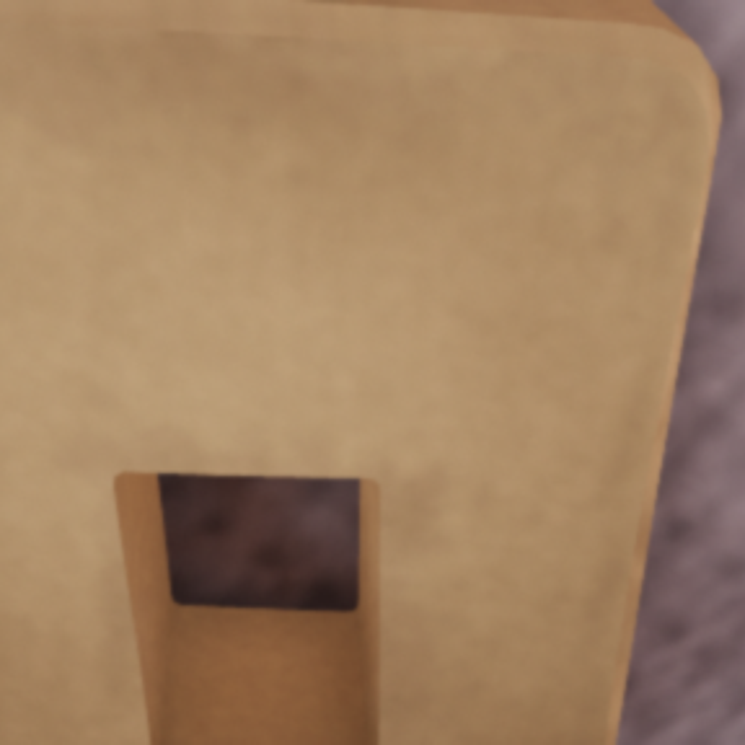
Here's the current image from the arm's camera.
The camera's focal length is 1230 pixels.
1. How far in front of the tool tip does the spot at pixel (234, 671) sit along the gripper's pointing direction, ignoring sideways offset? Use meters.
0.016 meters
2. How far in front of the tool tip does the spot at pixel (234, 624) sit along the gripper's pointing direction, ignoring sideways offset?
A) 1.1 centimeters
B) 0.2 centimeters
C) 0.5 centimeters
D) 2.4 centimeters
D
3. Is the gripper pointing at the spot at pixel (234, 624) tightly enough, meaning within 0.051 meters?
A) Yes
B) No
A
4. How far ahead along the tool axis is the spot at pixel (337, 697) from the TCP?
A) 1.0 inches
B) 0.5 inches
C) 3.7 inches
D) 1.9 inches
B
